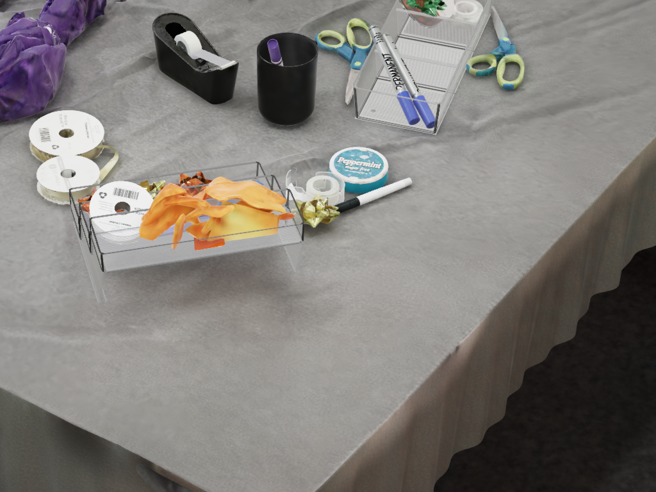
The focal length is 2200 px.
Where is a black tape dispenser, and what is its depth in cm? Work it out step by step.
Location: (221, 83)
Endpoints: (152, 25), (233, 93)
Apparent size = √((233 - 152)² + (93 - 25)²) = 106 px
Actual size ≈ 15.5 cm
Depth = focal length · actual size / apparent size = 2200 · 15.5 / 106 = 321.7 cm
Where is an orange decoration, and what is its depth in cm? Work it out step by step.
Location: (223, 218)
Endpoints: (141, 217), (282, 196)
Apparent size = √((282 - 141)² + (217 - 196)²) = 143 px
Actual size ≈ 17.4 cm
Depth = focal length · actual size / apparent size = 2200 · 17.4 / 143 = 267.7 cm
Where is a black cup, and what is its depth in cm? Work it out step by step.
Location: (297, 77)
Endpoints: (287, 32), (287, 125)
Apparent size = 125 - 32 = 93 px
Actual size ≈ 12.7 cm
Depth = focal length · actual size / apparent size = 2200 · 12.7 / 93 = 300.4 cm
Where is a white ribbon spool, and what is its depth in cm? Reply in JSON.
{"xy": [79, 173], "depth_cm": 288.0}
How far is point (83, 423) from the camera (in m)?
2.543
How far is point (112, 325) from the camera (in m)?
2.678
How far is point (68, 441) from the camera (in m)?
2.568
